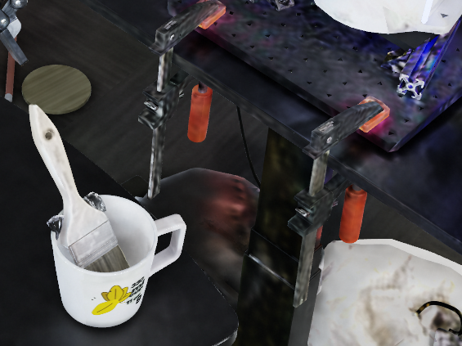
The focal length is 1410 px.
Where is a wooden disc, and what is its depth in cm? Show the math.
Position in the image: (56, 90)
Edges: (22, 89), (90, 89)
Size in pixels = 90 - 22 = 68 px
Actual size ~ 12.2 cm
Depth = focal length * actual size / size in pixels = 1410 * 12.2 / 68 = 253.0 cm
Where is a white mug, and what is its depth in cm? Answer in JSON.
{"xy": [82, 300], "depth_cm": 125.9}
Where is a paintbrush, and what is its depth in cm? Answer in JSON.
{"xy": [96, 231], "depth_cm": 127.9}
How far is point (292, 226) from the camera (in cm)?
140.6
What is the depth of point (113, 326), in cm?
129.4
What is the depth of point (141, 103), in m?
2.533
